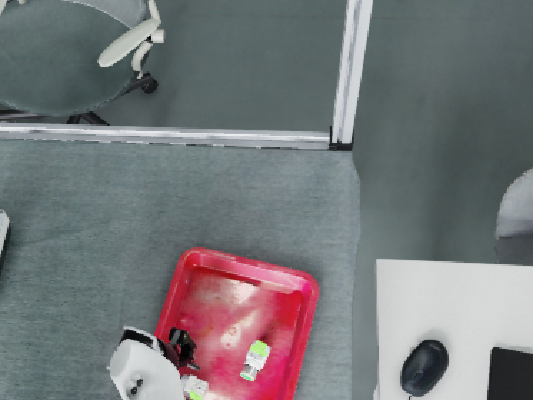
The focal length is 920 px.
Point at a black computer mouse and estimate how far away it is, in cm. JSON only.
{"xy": [415, 367], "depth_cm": 164.6}
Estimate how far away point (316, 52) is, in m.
2.822
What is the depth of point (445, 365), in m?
1.650
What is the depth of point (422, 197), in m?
2.537
